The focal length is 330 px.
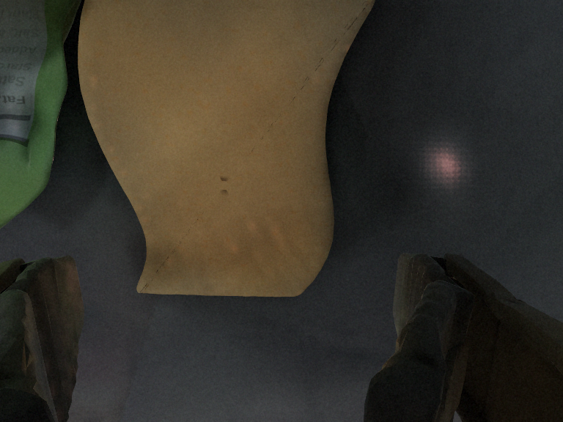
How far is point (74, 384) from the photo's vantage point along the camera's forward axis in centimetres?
8.7

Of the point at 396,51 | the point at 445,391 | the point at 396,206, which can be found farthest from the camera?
the point at 396,206

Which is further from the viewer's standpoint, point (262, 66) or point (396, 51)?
point (396, 51)

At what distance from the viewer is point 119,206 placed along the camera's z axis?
0.445 feet

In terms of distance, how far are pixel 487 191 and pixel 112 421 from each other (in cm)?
29.0

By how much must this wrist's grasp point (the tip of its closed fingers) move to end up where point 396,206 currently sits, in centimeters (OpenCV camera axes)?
(6.5, -2.6, 3.1)

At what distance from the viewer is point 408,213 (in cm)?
14.8

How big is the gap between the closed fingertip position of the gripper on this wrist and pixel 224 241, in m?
0.014

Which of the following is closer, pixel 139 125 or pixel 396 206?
pixel 139 125

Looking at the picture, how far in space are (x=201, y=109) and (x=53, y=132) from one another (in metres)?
0.046

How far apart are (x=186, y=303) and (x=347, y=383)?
127mm

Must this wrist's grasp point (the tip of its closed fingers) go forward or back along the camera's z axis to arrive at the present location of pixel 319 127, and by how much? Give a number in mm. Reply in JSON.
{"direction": "back", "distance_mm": 20}

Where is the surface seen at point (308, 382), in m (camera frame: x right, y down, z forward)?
(0.017, 0.114, 0.223)

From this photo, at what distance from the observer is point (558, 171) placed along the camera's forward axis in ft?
0.464

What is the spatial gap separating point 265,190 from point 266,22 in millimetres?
47

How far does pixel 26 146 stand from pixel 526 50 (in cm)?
16.2

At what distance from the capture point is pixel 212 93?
87 mm

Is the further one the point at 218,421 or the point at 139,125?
the point at 218,421

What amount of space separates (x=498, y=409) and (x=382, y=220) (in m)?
0.085

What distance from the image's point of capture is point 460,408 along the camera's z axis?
84 millimetres

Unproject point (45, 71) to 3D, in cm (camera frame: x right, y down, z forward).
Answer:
(-6.4, -3.8, 8.4)

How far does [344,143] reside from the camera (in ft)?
0.418

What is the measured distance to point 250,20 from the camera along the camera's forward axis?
0.257ft

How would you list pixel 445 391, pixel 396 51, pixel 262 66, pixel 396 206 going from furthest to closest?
pixel 396 206 → pixel 396 51 → pixel 262 66 → pixel 445 391

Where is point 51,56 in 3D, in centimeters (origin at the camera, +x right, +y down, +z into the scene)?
(-6.2, -4.2, 8.4)

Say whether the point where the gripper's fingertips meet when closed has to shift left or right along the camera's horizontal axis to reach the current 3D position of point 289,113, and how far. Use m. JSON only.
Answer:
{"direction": "right", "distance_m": 0.019}

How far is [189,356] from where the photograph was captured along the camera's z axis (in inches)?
7.86
